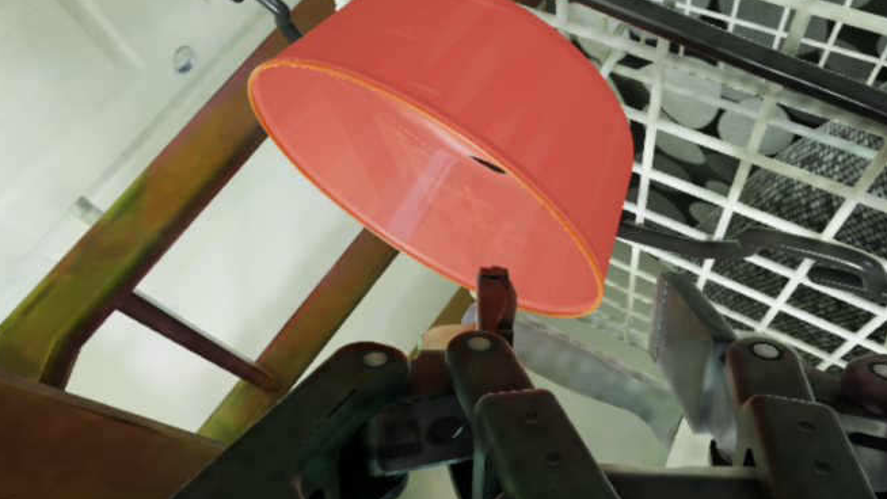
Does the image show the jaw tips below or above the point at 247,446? above
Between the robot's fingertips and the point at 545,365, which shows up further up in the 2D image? the robot's fingertips
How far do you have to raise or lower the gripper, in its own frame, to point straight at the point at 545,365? down 113 mm
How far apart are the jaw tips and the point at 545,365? 196 mm
